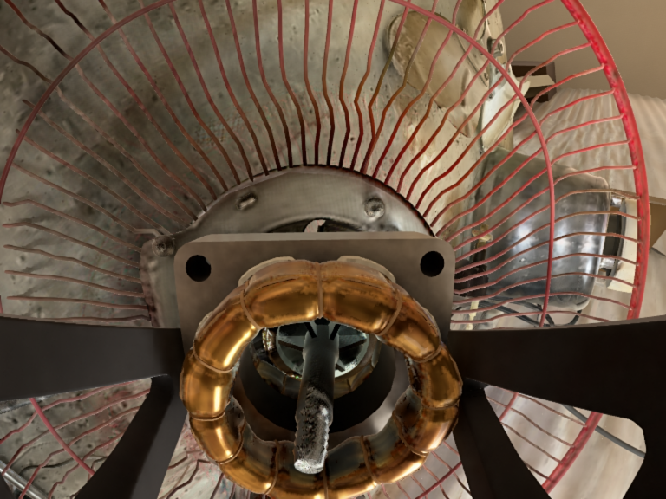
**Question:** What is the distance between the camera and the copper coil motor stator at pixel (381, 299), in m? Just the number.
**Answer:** 0.05

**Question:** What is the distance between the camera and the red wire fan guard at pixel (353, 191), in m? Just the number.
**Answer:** 0.10

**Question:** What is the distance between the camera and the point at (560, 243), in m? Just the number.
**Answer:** 0.26

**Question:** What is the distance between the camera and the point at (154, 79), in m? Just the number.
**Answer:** 0.10

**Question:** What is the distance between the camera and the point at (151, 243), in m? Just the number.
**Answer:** 0.09

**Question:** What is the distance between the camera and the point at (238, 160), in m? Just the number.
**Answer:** 0.13

